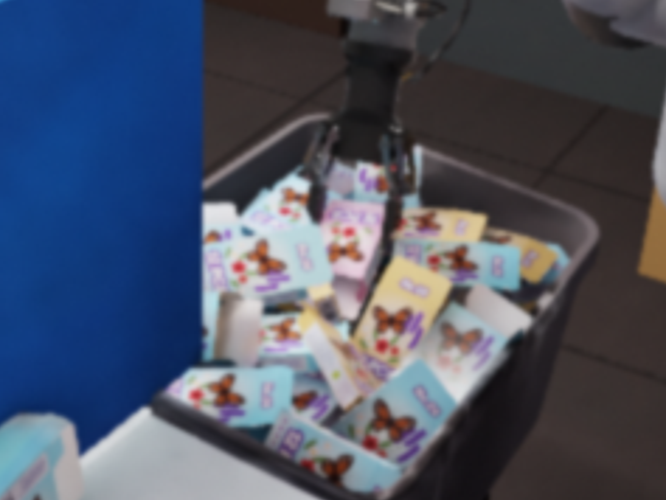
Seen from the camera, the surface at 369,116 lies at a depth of 134 centimetres.
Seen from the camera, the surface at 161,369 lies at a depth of 116 centimetres.
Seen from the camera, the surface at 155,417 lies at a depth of 114 centimetres.
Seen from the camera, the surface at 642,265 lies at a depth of 276 centimetres.
